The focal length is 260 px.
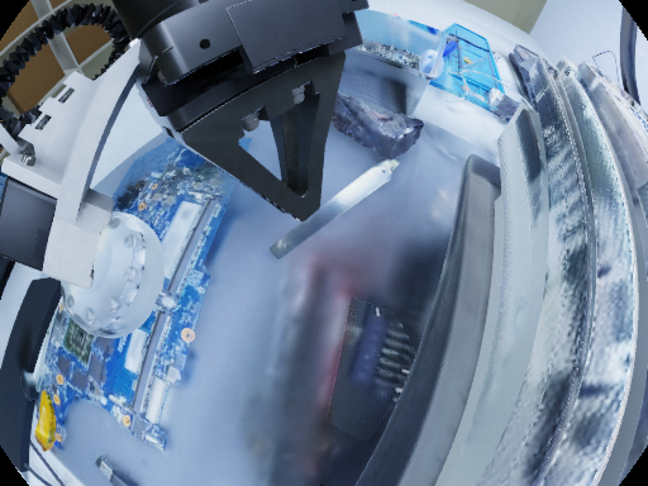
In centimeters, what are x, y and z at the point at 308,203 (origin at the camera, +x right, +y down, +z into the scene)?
(-0.8, -2.0, 12.8)

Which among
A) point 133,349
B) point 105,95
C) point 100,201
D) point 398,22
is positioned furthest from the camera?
point 398,22

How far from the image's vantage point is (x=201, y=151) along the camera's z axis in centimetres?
7.0

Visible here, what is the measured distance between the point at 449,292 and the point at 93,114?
13.8 cm

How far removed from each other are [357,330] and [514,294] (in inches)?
3.52

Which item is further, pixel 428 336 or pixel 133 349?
pixel 133 349

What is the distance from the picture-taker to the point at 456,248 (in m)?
0.11

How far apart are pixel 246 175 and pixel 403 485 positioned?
0.431 ft

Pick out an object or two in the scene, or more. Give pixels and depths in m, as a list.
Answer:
- blue motherboard (189, 229): 0.153 m
- silver metal strip (380, 174): 0.184 m

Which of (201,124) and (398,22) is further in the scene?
(398,22)

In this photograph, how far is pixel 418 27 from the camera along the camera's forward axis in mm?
232

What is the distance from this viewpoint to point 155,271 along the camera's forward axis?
0.424 feet

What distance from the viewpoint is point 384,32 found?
25.4 centimetres

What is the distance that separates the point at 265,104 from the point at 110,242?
0.12m

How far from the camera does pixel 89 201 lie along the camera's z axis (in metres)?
0.07

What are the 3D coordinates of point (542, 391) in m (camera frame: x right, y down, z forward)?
(0.034, 0.023, 0.026)

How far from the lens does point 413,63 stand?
242 mm

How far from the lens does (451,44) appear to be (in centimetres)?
28.5
